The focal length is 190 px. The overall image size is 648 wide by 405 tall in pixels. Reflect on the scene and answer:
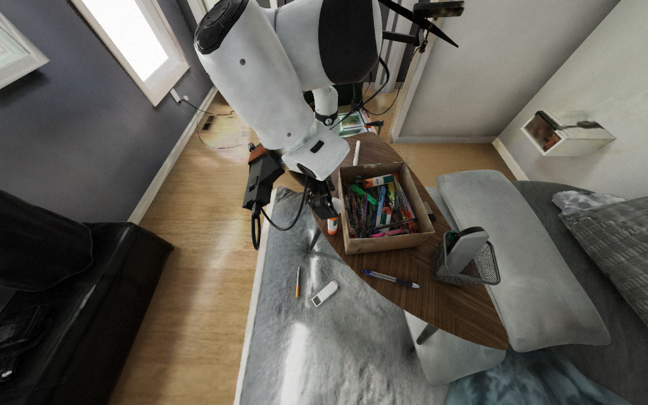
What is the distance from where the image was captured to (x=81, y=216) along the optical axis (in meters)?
1.281

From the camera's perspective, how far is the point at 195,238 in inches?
62.23

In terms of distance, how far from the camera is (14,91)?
1.046 metres

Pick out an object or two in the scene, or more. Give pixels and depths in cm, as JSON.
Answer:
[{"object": "brown cardboard box", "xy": [408, 188], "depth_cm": 55.1}, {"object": "mesh pen holder", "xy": [449, 278], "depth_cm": 42.2}]

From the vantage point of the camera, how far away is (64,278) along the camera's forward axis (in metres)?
0.986

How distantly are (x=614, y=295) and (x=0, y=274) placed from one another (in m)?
2.612

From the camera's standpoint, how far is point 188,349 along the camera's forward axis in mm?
1184

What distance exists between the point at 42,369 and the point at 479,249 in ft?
5.523

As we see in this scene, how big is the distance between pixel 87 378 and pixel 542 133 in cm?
310.8

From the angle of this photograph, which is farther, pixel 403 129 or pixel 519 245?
pixel 403 129

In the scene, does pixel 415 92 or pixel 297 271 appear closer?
pixel 297 271

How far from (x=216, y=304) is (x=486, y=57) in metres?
2.725

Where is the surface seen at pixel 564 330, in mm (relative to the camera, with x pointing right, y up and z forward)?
(817, -436, 651)

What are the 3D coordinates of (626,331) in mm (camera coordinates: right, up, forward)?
(1208, -514, 763)

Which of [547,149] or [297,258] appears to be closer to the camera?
[297,258]

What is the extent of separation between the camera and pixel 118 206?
4.988 feet

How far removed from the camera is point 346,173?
58.4cm

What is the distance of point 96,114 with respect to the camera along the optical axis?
4.516 ft
